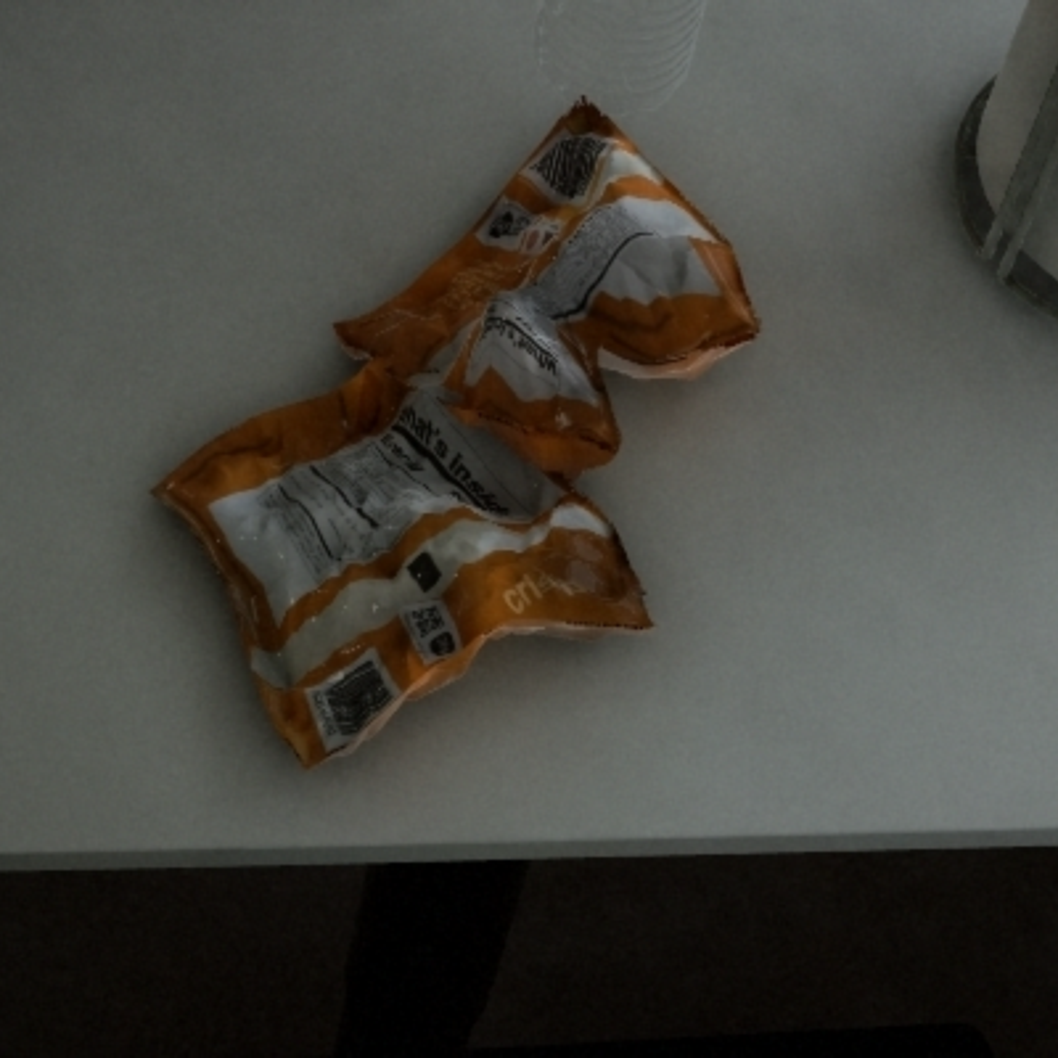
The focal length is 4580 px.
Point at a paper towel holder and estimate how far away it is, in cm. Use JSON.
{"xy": [1043, 120], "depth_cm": 165.2}
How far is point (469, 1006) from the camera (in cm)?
212.5
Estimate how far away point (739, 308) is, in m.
1.657
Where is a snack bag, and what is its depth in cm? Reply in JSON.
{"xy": [371, 583], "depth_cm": 161.2}
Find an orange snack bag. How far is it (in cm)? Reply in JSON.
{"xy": [567, 300], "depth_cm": 165.1}
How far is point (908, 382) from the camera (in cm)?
172.2
